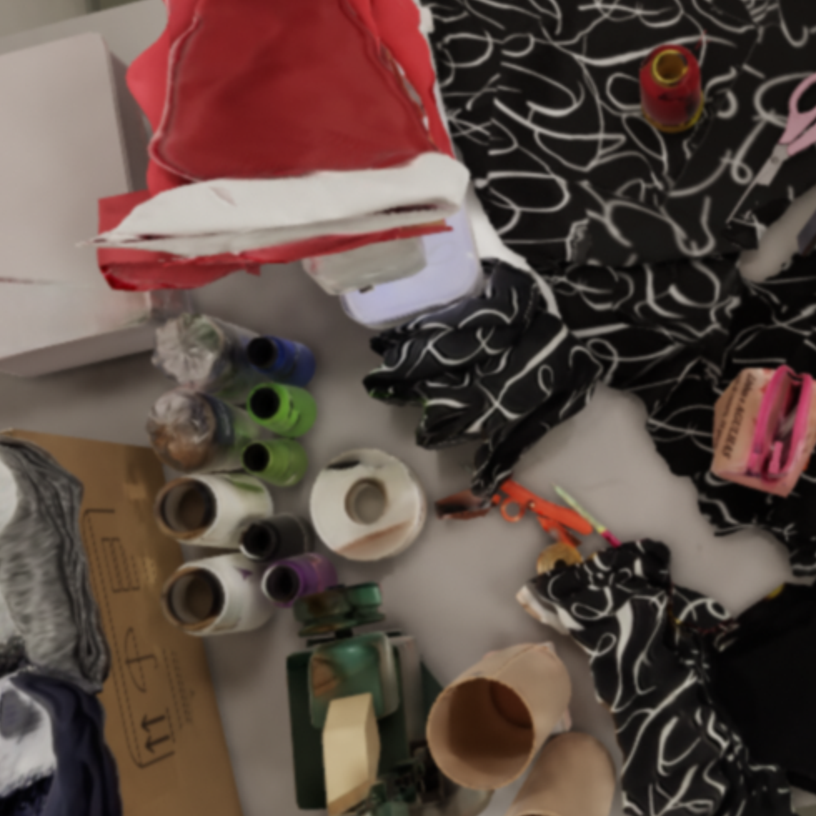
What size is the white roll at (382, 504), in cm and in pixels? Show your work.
Real size ≈ 10.7 cm
Edge pixels: (310, 504), (426, 504)
Size in pixels = 426 − 310 = 116 px
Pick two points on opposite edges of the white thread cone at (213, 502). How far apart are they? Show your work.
Real size ≈ 6.3 cm
Edge pixels: (213, 475), (213, 545)
Size in pixels = 545 − 475 = 70 px
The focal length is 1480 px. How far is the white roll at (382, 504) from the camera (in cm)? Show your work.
Distance from the camera = focal length × real size / size in pixels = 1480 × 10.7 / 116 = 136.5 cm
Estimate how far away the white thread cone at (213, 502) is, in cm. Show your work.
Distance from the camera = focal length × real size / size in pixels = 1480 × 6.3 / 70 = 133.2 cm
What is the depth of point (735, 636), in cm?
131.3
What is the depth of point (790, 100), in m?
1.40
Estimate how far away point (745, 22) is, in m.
1.43
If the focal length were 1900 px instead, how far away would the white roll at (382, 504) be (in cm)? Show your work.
Distance from the camera = focal length × real size / size in pixels = 1900 × 10.7 / 116 = 175.3 cm
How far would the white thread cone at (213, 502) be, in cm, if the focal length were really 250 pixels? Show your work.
Distance from the camera = focal length × real size / size in pixels = 250 × 6.3 / 70 = 22.5 cm
